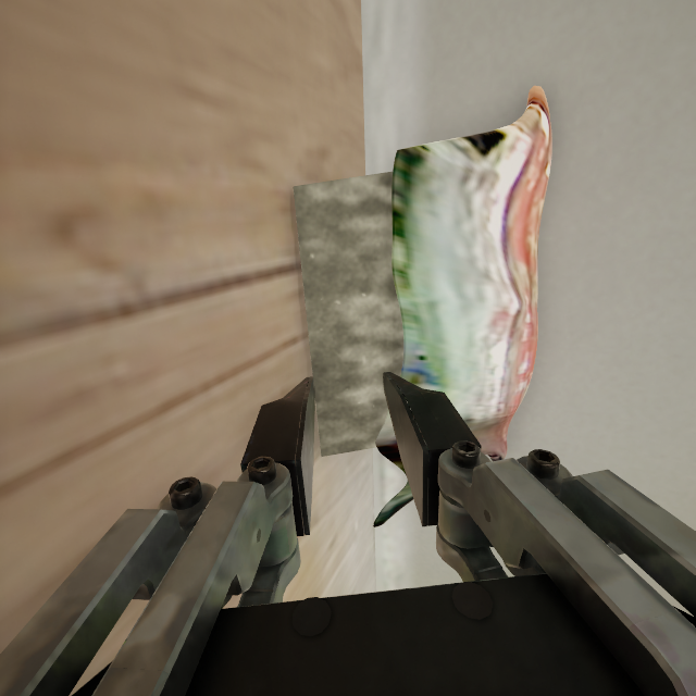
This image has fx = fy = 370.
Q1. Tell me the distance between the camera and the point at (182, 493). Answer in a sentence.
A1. The z-distance from the camera to the point at (182, 493) is 0.062 m.

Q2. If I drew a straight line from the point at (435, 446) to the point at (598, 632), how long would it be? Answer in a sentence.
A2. Measured point to point, the point at (435, 446) and the point at (598, 632) are 0.041 m apart.

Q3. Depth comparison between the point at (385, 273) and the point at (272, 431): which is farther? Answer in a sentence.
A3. Between the point at (385, 273) and the point at (272, 431), the greater distance from the camera belongs to the point at (385, 273).

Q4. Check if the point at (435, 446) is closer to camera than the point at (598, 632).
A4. No

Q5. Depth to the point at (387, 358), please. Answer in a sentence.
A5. From the look of it, the point at (387, 358) is 0.140 m from the camera.

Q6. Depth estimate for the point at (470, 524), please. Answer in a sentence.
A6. From where the picture was taken, the point at (470, 524) is about 0.069 m away.

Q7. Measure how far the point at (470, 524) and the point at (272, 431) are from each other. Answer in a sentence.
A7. From the point at (470, 524) to the point at (272, 431) it is 0.047 m.

